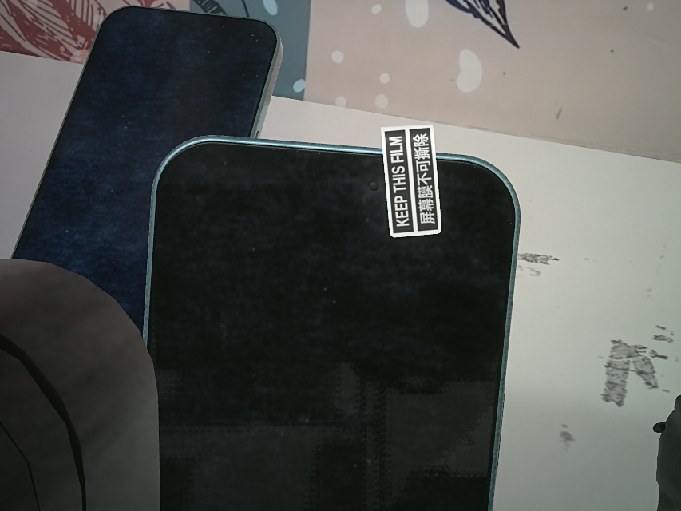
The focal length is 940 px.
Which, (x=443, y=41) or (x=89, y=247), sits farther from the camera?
(x=443, y=41)

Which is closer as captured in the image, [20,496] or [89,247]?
[20,496]

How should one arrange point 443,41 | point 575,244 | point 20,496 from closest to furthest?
point 20,496
point 575,244
point 443,41

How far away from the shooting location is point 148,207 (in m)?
0.319

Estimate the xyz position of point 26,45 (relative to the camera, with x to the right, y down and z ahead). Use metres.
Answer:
(-0.233, -0.156, 0.699)

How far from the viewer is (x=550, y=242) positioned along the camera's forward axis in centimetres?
48.9

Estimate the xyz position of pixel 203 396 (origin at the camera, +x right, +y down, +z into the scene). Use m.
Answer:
(-0.027, 0.028, 0.185)

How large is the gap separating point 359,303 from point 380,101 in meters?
0.483

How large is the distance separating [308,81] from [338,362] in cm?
49.5

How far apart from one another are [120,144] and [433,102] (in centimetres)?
34.7

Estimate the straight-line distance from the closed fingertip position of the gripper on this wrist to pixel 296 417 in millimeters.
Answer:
72

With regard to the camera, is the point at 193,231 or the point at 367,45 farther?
the point at 367,45

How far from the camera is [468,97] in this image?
2.082ft

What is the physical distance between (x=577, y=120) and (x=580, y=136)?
0.42 inches

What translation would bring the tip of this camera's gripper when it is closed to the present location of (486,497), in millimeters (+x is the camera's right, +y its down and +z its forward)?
(36, 21, 72)

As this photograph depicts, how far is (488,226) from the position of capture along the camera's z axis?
0.179 metres

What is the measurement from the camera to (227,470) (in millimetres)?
186

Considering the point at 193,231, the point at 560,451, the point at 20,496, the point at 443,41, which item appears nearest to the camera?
the point at 20,496

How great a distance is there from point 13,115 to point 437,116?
10.84 inches

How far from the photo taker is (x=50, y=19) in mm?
686

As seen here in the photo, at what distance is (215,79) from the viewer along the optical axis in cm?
33.8

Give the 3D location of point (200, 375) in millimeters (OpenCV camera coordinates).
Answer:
(-27, 24, 184)

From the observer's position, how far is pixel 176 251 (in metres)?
0.182

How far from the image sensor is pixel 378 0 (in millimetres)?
622

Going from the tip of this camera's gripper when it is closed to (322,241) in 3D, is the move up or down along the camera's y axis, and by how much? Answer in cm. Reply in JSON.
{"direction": "up", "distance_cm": 2.9}

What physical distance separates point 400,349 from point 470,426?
21 mm

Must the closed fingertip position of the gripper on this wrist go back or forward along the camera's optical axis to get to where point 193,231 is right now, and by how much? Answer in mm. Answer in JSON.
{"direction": "forward", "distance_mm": 70}
